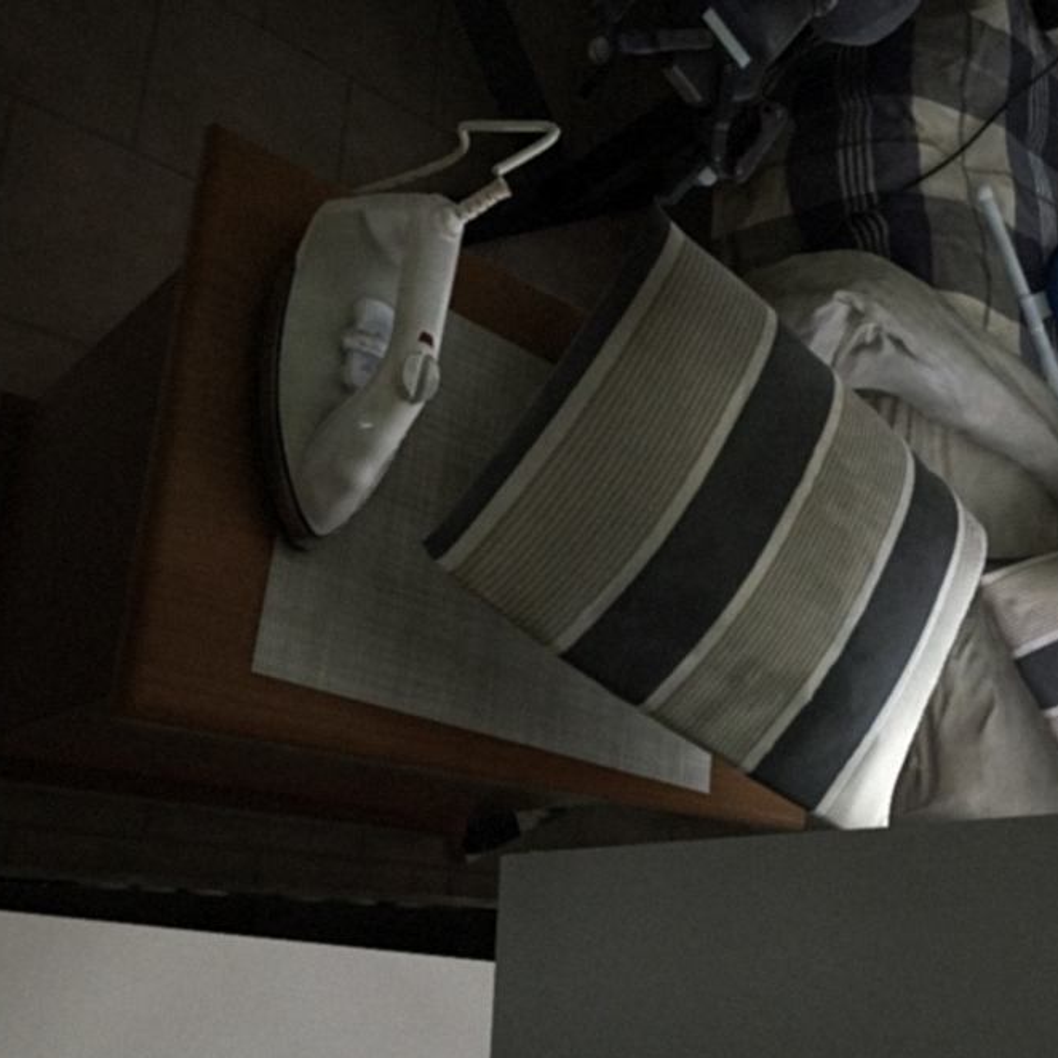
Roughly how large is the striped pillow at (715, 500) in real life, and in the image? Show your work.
Actual size ≈ 39.0 cm
Edges: (543, 385), (945, 654)
Size in pixels = √((945 - 543)² + (654 - 385)²) = 484 px
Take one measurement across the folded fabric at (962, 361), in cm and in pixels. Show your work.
Actual size ≈ 12.4 cm
Edges: (924, 415), (985, 332)
Size in pixels = √((985 - 924)² + (415 - 332)²) = 103 px
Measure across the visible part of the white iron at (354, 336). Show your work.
Actual size ≈ 24.4 cm
Edges: (279, 533), (409, 193)
Size in pixels = √((409 - 279)² + (533 - 193)²) = 364 px
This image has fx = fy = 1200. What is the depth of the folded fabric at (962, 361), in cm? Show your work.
Depth = focal length · actual size / size in pixels = 1200 · 12.4 / 103 = 144.5 cm
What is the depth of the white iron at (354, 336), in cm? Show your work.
Depth = focal length · actual size / size in pixels = 1200 · 24.4 / 364 = 80.4 cm
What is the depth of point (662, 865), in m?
0.649
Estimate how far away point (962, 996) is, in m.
0.504
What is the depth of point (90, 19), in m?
1.480
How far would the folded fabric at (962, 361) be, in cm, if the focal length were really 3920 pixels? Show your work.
Depth = focal length · actual size / size in pixels = 3920 · 12.4 / 103 = 471.9 cm
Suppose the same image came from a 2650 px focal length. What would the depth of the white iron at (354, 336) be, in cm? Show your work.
Depth = focal length · actual size / size in pixels = 2650 · 24.4 / 364 = 177.6 cm
